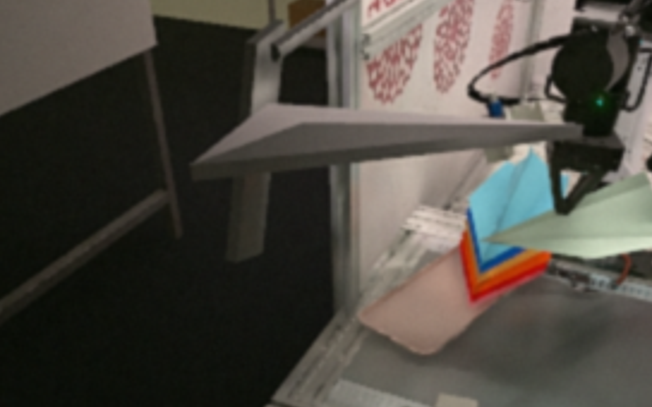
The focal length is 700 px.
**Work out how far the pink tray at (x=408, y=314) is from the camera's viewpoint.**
around 38 inches

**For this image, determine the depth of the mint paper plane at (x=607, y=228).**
around 31 inches

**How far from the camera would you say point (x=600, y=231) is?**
around 31 inches

